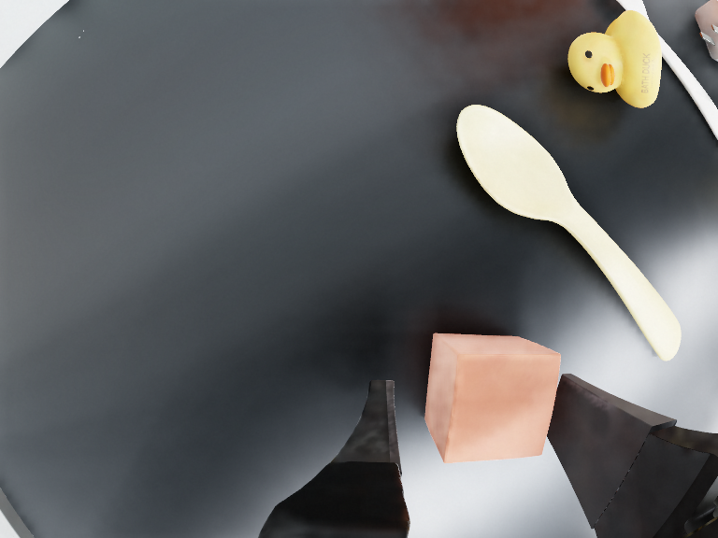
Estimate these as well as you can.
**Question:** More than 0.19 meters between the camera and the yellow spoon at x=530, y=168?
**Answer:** No

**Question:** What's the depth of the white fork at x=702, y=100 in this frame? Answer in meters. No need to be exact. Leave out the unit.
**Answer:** 0.13

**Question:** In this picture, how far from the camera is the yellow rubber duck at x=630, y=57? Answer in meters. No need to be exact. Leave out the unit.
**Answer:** 0.10

